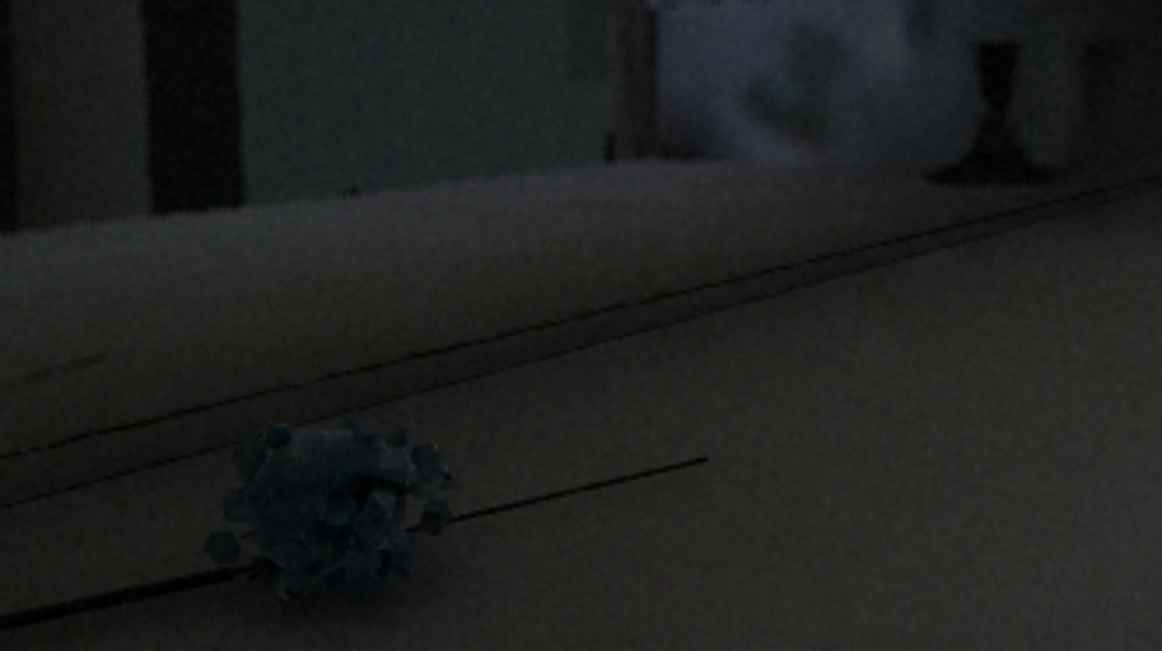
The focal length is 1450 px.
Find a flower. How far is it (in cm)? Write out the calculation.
Location: (309, 498)
Edges: (305, 430), (326, 598)
Size in the image = √((326 - 305)² + (598 - 430)²) = 169 px
True size ≈ 2.7 cm
Distance = focal length · true size / size in the image = 1450 · 2.7 / 169 = 23.2 cm
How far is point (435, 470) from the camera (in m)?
0.242
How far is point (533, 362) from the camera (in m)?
0.413
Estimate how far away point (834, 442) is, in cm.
32.5
